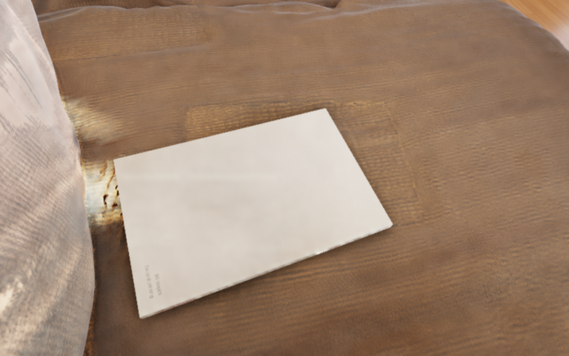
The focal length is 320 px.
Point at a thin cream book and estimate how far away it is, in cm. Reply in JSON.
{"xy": [225, 225], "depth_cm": 23.3}
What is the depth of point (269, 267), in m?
0.220
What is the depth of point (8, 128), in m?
0.159
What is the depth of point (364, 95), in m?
0.320
